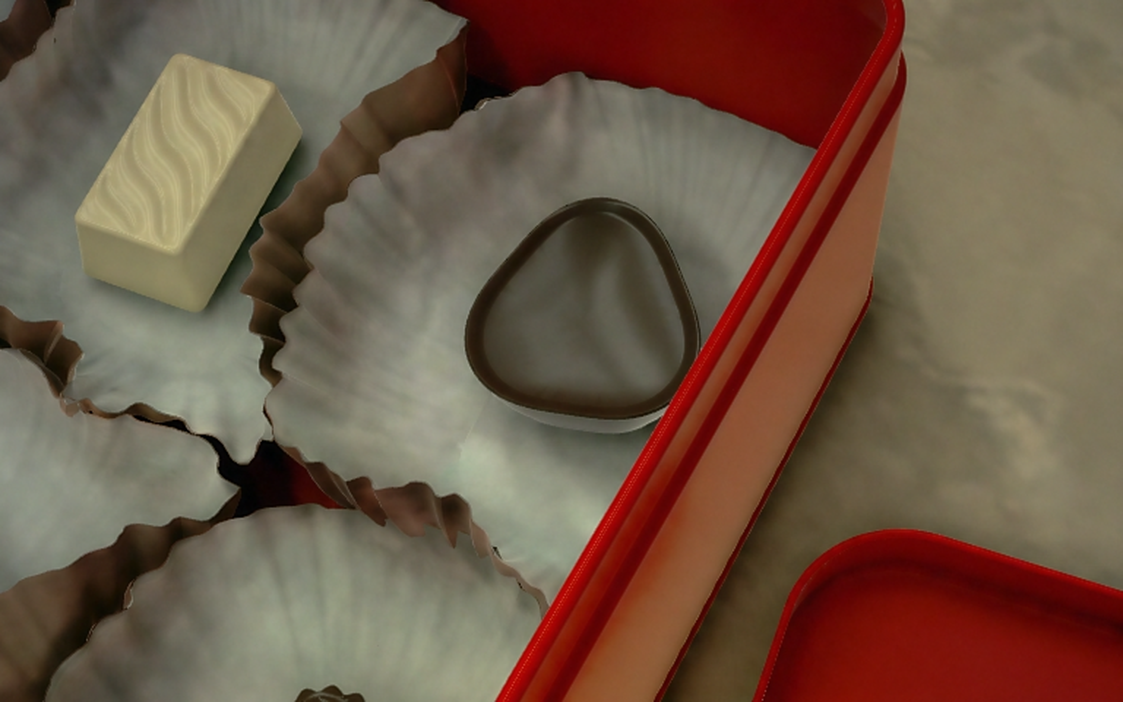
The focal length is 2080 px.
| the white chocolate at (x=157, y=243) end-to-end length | 37 millimeters. |
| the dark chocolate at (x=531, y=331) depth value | 292 millimeters. |
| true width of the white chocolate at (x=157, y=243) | 23 millimeters. |
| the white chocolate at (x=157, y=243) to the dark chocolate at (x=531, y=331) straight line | 57 millimeters. |
